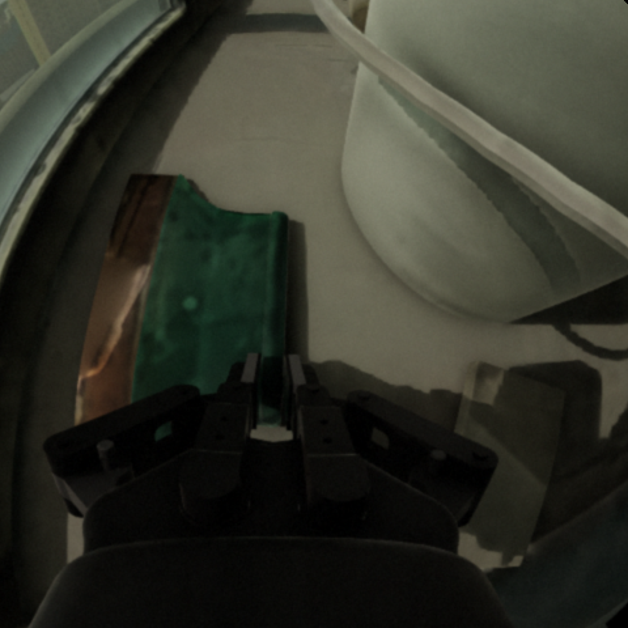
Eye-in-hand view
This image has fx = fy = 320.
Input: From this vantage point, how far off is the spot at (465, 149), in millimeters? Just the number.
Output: 99
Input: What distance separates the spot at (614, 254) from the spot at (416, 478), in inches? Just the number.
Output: 4.5
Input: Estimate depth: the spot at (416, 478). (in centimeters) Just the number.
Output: 7.9
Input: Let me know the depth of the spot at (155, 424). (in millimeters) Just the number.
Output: 85
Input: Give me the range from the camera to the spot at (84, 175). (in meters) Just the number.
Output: 0.186
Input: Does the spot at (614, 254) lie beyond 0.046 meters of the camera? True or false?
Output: True
